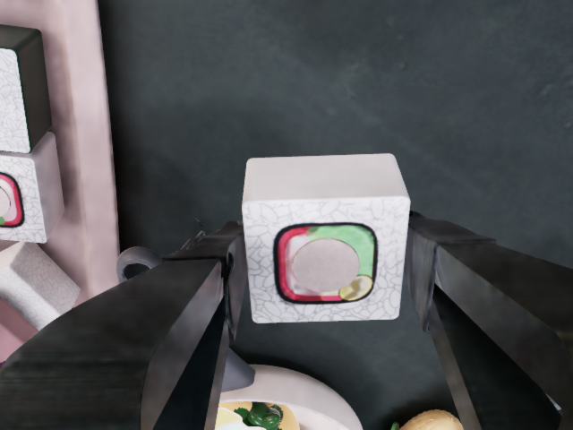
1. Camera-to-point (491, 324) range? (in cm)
9.3
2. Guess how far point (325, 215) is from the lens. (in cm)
12.5
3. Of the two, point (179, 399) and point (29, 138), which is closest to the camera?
point (179, 399)
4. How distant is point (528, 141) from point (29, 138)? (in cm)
17.8
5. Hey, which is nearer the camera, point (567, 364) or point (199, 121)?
point (567, 364)
